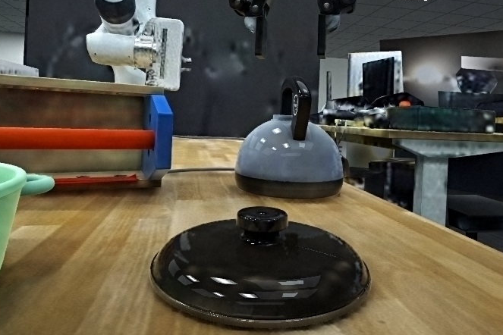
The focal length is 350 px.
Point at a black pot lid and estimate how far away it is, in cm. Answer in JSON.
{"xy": [253, 286], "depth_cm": 15.5}
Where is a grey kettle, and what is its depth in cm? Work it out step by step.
Location: (290, 171)
Opposite edges: (289, 76), (289, 198)
Span in the image = 198 - 76 = 122 px
Actual span ≈ 14.9 cm
Distance = focal length × actual span / span in the image = 350 × 14.9 / 122 = 42.7 cm
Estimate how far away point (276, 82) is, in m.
2.243
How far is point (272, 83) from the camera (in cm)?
223.7
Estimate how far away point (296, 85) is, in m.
0.400
